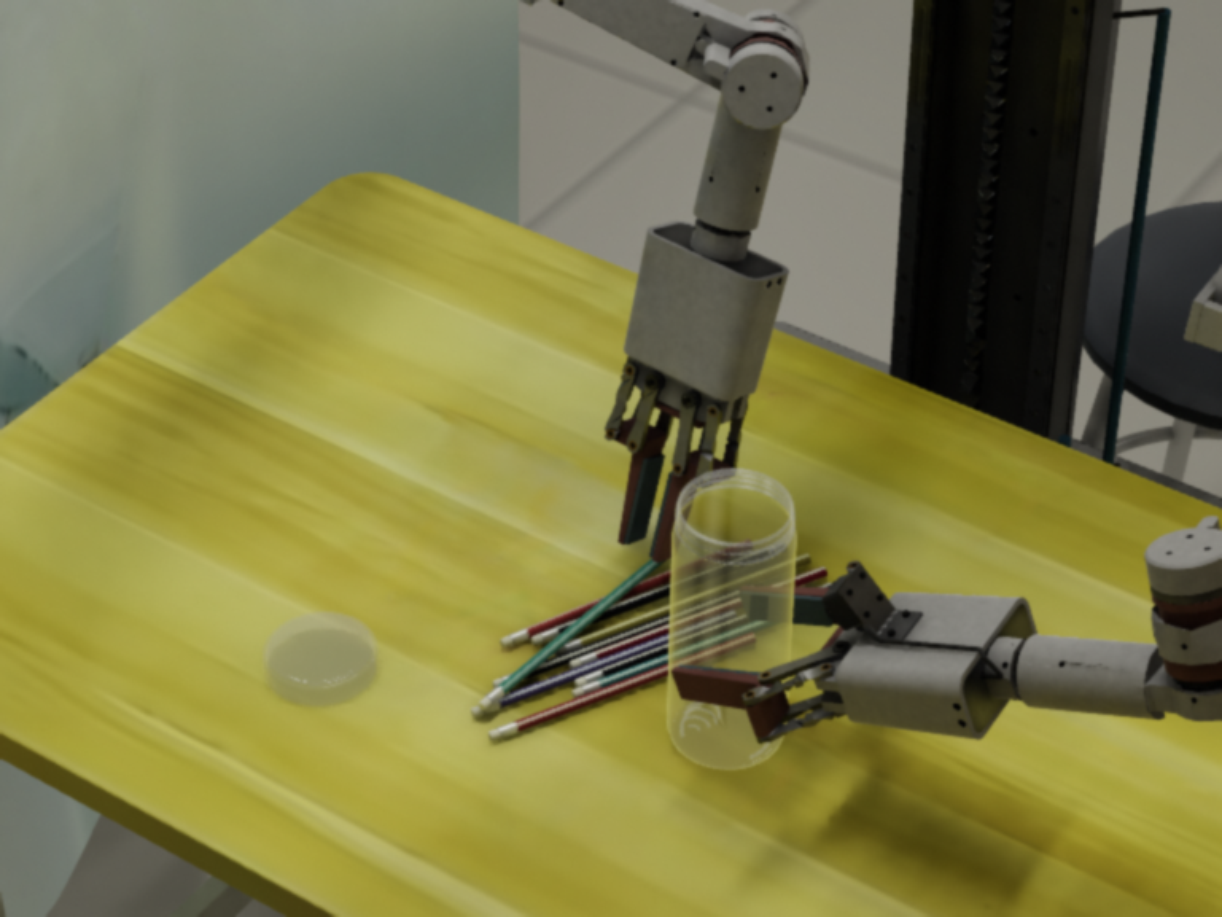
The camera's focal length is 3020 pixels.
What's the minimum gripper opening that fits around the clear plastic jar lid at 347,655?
Just about 0.07 m.
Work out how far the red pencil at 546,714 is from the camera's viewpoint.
1.82 m.
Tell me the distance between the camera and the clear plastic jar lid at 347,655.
Around 1.85 m.
